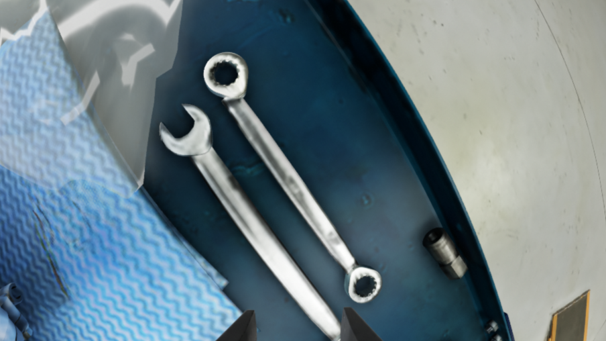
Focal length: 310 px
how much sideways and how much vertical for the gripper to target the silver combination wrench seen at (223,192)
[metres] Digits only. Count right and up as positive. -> (-0.039, +0.028)
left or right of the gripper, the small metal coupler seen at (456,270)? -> right
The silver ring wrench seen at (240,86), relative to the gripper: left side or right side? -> left
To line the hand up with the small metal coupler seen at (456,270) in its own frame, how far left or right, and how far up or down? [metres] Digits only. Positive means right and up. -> (+0.101, -0.028)
